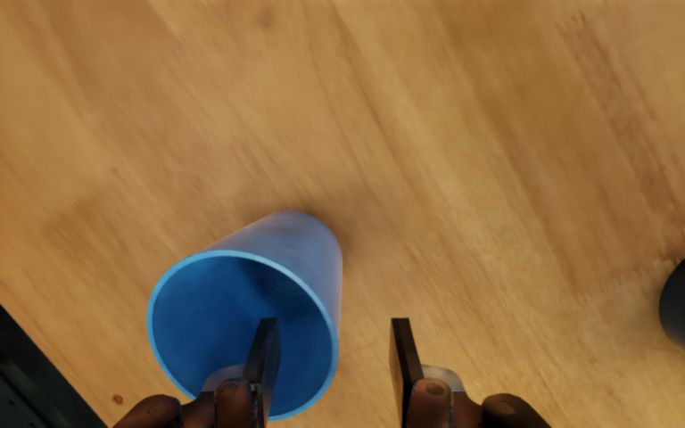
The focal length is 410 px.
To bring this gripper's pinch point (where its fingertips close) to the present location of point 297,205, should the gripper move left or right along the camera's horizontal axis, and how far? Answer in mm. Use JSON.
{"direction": "left", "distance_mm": 22}

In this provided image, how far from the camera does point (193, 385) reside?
17.4 centimetres

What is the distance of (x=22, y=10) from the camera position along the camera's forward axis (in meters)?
0.216

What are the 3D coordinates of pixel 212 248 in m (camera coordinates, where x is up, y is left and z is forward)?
(-0.013, 0.048, 0.152)

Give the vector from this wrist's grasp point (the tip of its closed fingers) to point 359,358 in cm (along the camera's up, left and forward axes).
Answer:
(-3.9, -1.4, 8.6)

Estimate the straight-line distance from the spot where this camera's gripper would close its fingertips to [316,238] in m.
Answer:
0.048

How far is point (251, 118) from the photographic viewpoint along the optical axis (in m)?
0.216

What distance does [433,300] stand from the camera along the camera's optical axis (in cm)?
23.3

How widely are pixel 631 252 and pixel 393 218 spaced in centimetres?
12.1

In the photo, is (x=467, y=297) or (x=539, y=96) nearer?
(x=539, y=96)

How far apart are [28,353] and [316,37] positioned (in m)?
0.349

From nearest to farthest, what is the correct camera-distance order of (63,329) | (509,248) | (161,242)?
(509,248), (161,242), (63,329)

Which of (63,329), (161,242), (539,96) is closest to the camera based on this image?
(539,96)

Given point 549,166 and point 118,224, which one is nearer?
point 549,166

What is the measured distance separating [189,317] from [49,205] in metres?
0.139

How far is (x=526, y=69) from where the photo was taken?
19.0cm

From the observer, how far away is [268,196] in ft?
0.749

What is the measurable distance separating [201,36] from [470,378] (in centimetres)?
24.3

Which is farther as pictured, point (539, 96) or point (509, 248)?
point (509, 248)

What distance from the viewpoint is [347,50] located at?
0.651 feet

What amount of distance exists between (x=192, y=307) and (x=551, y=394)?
0.209 m

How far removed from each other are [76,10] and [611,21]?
0.258 meters

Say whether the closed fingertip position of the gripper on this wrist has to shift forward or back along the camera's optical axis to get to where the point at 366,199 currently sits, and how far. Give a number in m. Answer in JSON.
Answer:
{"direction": "forward", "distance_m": 0.054}

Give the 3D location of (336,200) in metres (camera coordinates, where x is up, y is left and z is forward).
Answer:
(0.008, 0.003, 0.223)

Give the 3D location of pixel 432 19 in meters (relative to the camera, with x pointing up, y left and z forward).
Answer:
(0.090, -0.041, 0.189)

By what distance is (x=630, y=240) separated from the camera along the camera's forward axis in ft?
0.677

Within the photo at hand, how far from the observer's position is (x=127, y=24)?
8.28 inches
